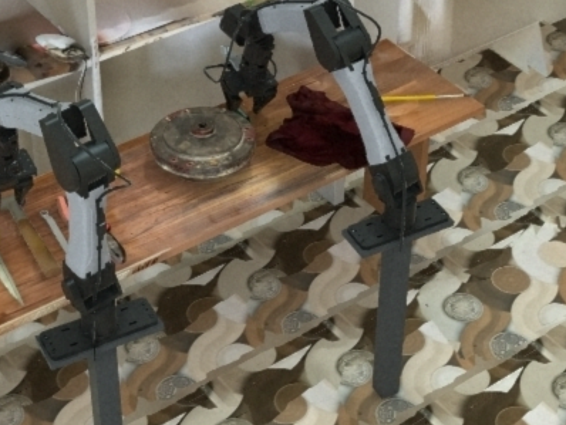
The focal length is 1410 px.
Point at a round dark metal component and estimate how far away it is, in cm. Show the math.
Position in the image: (179, 141)
Endpoints: (149, 144), (255, 144)
Apparent size = 255 - 149 = 106 px
True size ≈ 21.1 cm
Distance from the camera = focal length × true size / apparent size = 1410 × 21.1 / 106 = 280.7 cm
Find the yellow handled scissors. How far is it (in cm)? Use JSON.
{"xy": [2, 266], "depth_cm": 260.7}
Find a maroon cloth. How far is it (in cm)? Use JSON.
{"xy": [310, 122], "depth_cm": 300.7}
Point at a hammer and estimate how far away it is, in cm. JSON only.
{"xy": [36, 240], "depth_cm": 263.9}
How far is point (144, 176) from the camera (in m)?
2.85
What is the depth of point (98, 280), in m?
2.40
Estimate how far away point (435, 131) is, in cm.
303.4
